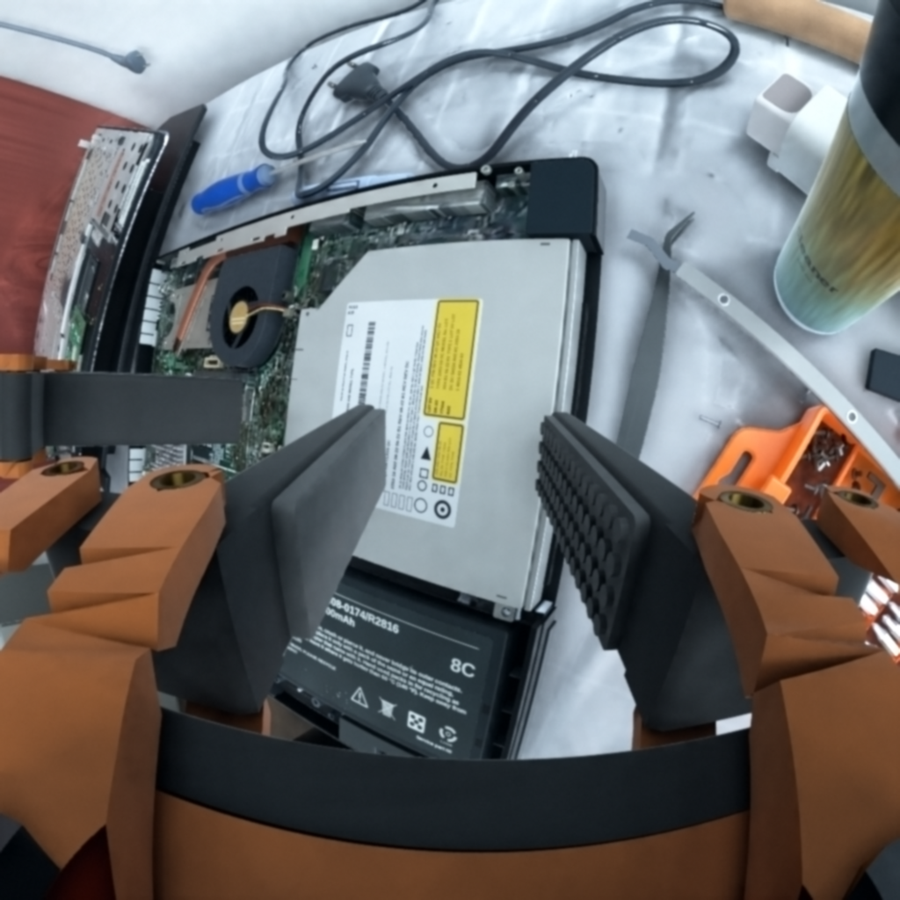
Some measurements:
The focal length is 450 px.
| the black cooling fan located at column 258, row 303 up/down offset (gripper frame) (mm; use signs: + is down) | -48 |
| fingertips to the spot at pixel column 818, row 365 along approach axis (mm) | 17 |
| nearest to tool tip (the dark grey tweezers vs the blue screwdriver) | dark grey tweezers |
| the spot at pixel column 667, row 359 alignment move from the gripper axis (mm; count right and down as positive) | [+73, -23] |
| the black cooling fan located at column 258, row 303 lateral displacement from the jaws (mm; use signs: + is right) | -107 |
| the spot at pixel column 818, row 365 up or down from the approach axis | up |
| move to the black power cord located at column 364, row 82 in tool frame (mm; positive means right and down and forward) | [-57, -184, +133] |
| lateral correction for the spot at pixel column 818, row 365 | right |
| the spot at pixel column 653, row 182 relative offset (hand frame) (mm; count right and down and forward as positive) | [+75, -94, +58] |
